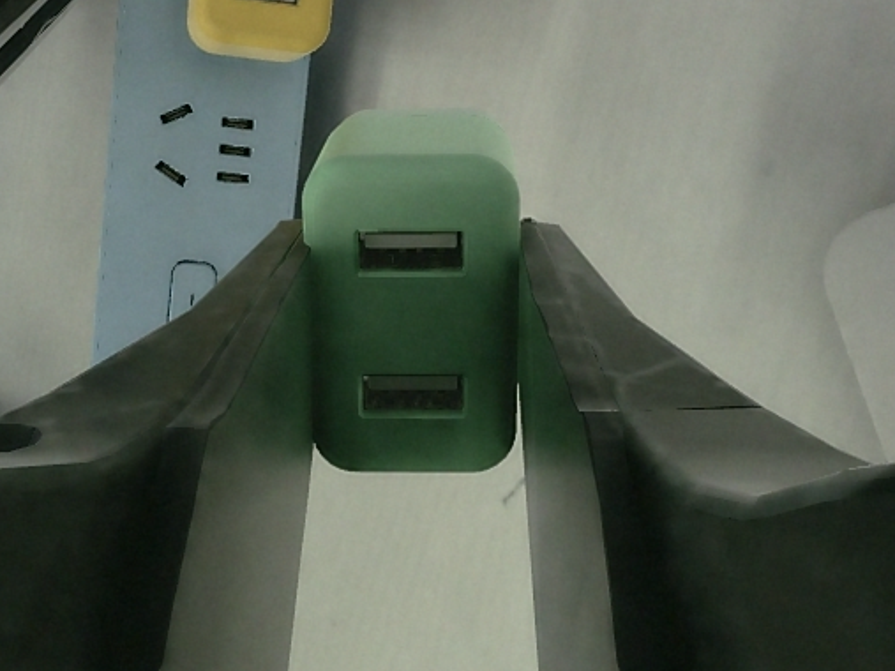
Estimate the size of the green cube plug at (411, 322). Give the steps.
Real size ≈ 5.0 cm
Endpoints: (411, 109), (411, 472)
Size in the image = 472 - 109 = 363 px
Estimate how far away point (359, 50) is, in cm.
27.5
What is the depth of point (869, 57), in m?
0.21
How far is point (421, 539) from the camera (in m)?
0.27
